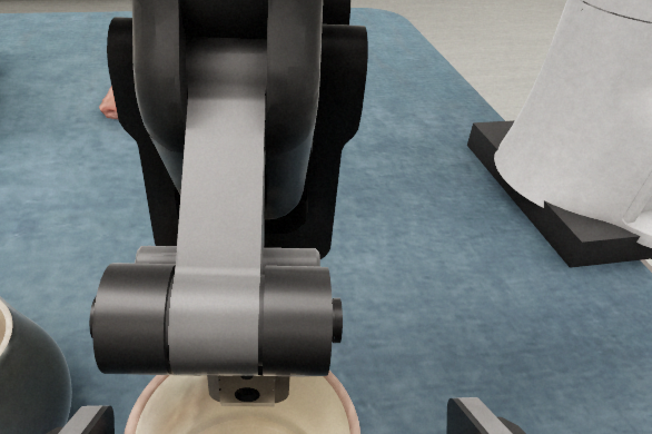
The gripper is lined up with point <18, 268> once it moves 17cm left and 1cm up.
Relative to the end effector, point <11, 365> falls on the left.
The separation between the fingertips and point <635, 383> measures 26cm.
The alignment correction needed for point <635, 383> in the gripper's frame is 21cm right and 5cm down.
